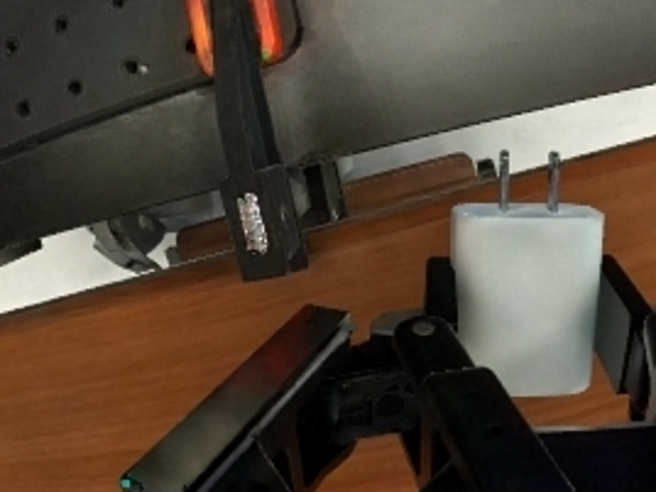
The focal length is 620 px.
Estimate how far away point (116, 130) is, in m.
0.220
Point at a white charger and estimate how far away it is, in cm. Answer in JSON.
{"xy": [539, 326], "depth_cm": 15.0}
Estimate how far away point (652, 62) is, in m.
0.219
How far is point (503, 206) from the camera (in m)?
0.152
